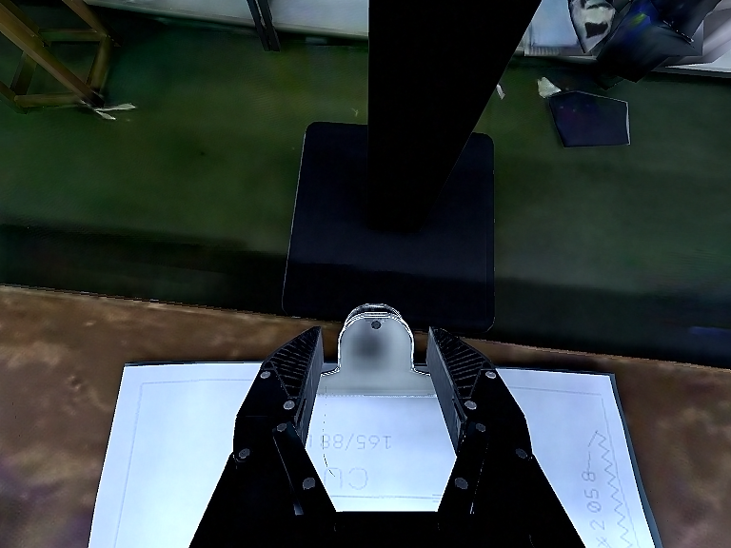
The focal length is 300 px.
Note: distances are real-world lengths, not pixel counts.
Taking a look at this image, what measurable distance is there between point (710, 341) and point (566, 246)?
55.2 cm

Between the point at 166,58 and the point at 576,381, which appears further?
the point at 166,58

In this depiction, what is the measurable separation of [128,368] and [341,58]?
1410 mm

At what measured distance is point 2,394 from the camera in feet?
0.709

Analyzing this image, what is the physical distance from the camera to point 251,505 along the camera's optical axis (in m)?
0.092

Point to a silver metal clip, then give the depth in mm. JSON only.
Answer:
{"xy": [364, 341], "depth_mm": 194}

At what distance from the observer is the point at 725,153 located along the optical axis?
1149mm

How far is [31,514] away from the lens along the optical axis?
201 millimetres

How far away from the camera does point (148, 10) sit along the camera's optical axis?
1.177m

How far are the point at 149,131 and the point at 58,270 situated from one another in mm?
607

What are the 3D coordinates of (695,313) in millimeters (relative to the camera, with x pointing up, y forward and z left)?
(-136, 1027, -1136)

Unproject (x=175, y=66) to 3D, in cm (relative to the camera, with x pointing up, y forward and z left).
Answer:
(85.7, 122.8, 78.3)

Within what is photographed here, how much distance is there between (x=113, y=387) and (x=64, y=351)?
48mm

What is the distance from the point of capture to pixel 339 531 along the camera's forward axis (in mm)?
72

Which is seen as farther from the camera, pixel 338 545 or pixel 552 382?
pixel 552 382

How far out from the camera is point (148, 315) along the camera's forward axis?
0.746 ft

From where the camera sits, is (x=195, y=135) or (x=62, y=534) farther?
(x=195, y=135)

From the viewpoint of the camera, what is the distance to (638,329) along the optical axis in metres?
1.016
